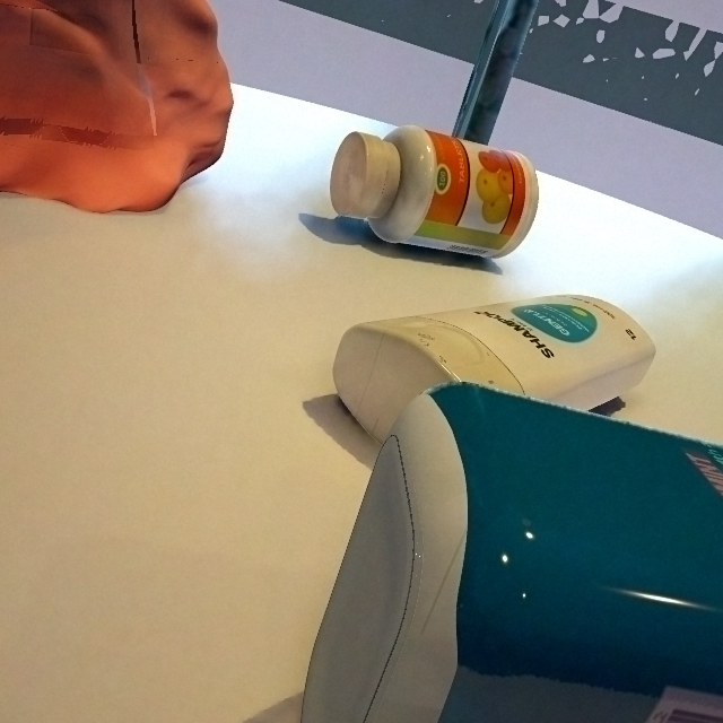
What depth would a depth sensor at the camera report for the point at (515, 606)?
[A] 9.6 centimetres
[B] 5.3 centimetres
[B]

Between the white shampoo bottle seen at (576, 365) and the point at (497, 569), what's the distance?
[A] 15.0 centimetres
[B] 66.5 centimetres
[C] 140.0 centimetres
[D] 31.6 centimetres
[A]

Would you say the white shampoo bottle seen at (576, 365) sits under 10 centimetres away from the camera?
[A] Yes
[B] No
[B]

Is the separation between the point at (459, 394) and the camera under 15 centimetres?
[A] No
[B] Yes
[B]

